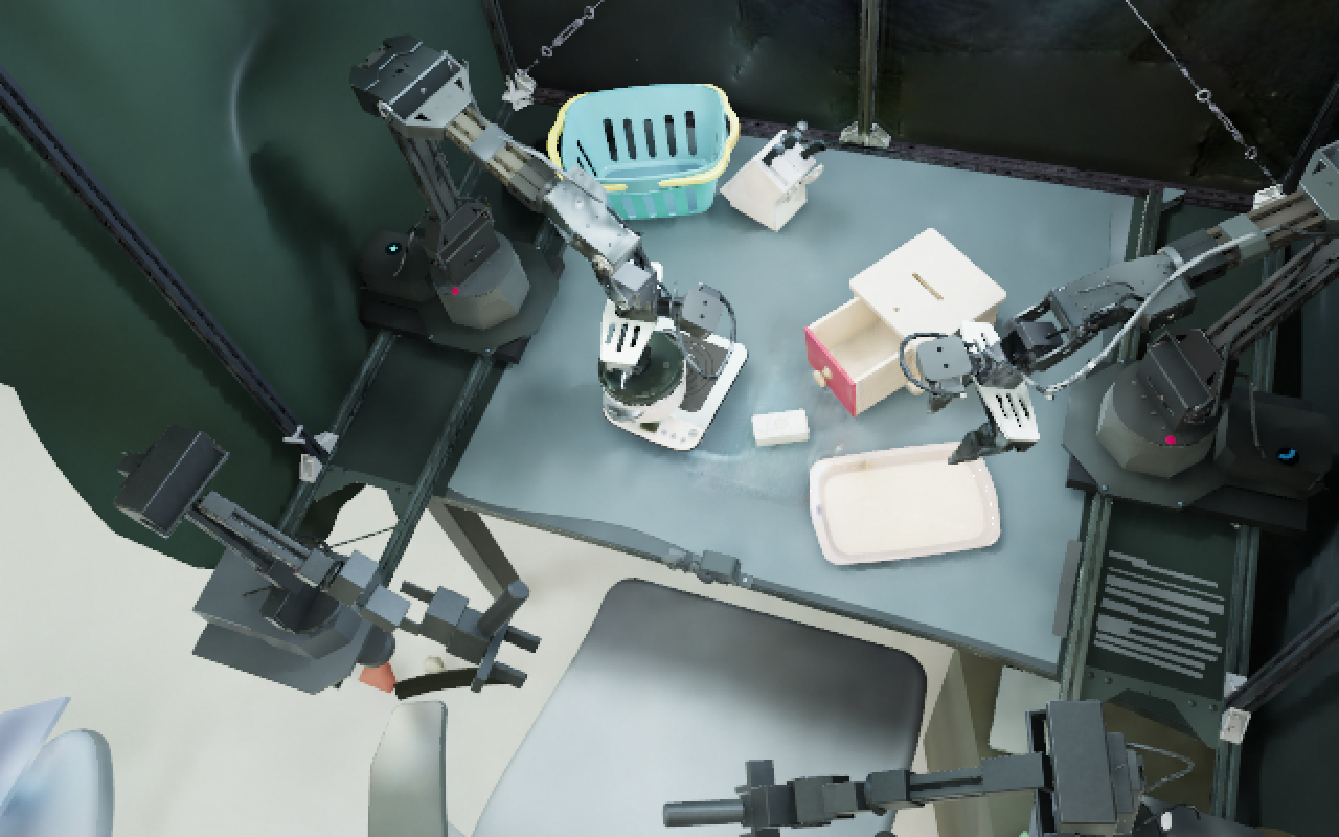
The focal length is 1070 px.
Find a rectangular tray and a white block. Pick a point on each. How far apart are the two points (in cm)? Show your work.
Rectangular tray: pixel (913, 480), depth ≈ 139.0 cm
White block: pixel (785, 434), depth ≈ 142.5 cm
Offset in the image plane ≈ 17.3 cm
Depth offset = 142.5 - 139.0 = 3.5 cm
Straight-line distance = √(offset in the image plane² + depth offset²) = √(17.3² + 3.5²) = 17.7 cm
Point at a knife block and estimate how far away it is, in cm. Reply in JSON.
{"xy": [752, 199], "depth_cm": 160.1}
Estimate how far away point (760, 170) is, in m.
1.529
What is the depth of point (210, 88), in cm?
117.9
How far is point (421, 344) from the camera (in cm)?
160.3
